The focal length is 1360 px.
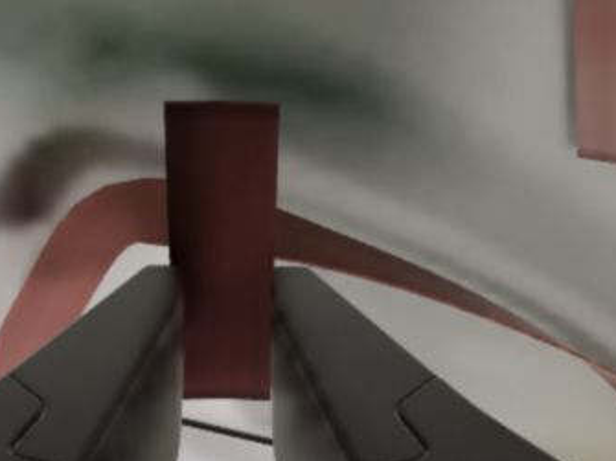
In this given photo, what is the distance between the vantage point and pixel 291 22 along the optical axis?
0.184m

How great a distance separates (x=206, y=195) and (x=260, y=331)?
0.83 inches

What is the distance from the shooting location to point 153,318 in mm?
127

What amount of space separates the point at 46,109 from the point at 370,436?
0.394 ft

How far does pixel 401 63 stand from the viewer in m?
0.183

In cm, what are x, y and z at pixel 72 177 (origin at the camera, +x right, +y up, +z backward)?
(-3.8, 0.9, -21.6)

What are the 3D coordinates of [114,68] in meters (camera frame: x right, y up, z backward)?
(-0.028, 0.024, -0.198)

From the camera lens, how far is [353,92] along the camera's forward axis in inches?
7.44

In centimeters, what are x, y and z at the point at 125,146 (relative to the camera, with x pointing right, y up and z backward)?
(-2.8, 1.3, -20.8)

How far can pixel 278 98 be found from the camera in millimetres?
193

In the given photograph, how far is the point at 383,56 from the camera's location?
18.3cm

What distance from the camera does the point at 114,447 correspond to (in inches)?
4.20

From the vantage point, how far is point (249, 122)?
0.430ft

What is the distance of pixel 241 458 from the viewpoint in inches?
10.12
